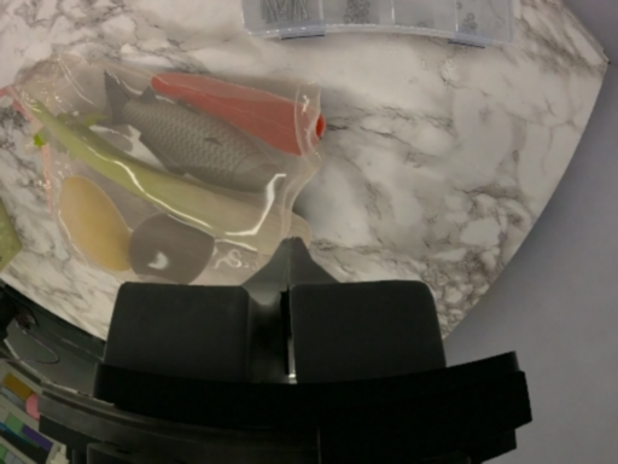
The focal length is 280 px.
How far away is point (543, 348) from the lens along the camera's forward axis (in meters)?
0.235

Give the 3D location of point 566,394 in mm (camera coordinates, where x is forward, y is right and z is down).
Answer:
(178, 276, 174)

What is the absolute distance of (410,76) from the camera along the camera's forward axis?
20.3cm

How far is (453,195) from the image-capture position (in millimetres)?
258

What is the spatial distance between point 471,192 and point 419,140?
8.2 centimetres

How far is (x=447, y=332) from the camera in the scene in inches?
14.50

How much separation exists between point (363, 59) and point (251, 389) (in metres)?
0.237

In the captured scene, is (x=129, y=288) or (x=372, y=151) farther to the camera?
(x=372, y=151)

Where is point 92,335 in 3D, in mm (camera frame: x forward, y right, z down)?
(432, -439, 209)

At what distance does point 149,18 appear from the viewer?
17.4 centimetres

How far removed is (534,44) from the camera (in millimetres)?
169

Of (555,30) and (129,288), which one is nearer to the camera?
(129,288)

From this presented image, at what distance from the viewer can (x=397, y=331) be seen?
33 mm

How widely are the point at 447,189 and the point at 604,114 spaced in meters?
0.268

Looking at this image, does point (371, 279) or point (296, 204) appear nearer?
point (296, 204)

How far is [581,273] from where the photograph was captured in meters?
0.216

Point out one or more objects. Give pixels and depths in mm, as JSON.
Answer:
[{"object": "clear plastic bag", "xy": [200, 138], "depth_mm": 152}]

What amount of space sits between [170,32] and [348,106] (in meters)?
0.171
